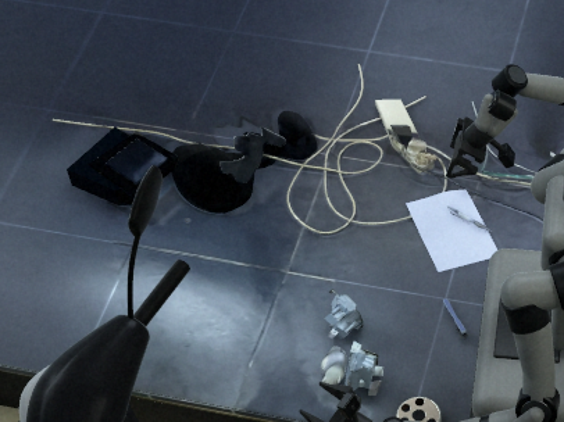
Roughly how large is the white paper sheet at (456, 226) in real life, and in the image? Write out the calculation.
Real size ≈ 16.9 cm
Edge pixels: (423, 242), (480, 215)
Apparent size = √((480 - 423)² + (242 - 215)²) = 63 px
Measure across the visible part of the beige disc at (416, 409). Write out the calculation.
Real size ≈ 9.5 cm
Edge pixels: (399, 409), (438, 409)
Apparent size = 438 - 399 = 39 px
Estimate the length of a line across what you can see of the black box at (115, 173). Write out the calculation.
Real size ≈ 20.9 cm
Edge pixels: (92, 194), (151, 141)
Apparent size = √((151 - 92)² + (194 - 141)²) = 79 px
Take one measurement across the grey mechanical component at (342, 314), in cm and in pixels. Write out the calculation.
Real size ≈ 10.6 cm
Edge pixels: (337, 292), (347, 335)
Apparent size = √((347 - 337)² + (335 - 292)²) = 44 px
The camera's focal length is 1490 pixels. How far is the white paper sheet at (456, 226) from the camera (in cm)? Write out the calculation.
Depth = focal length × real size / apparent size = 1490 × 16.9 / 63 = 399.7 cm
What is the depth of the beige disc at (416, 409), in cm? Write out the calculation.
Depth = focal length × real size / apparent size = 1490 × 9.5 / 39 = 362.9 cm
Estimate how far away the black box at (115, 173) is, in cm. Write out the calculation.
Depth = focal length × real size / apparent size = 1490 × 20.9 / 79 = 394.2 cm
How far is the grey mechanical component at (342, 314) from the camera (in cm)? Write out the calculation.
Depth = focal length × real size / apparent size = 1490 × 10.6 / 44 = 359.0 cm
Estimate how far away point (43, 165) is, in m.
4.039
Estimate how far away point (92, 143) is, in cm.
409.2
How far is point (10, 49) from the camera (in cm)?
435.2
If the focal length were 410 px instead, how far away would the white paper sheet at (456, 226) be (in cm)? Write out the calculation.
Depth = focal length × real size / apparent size = 410 × 16.9 / 63 = 110.0 cm
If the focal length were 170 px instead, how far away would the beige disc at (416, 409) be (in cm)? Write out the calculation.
Depth = focal length × real size / apparent size = 170 × 9.5 / 39 = 41.4 cm
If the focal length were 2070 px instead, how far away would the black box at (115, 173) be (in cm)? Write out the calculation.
Depth = focal length × real size / apparent size = 2070 × 20.9 / 79 = 547.6 cm
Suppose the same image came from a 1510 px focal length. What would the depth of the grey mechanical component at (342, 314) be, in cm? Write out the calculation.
Depth = focal length × real size / apparent size = 1510 × 10.6 / 44 = 363.8 cm
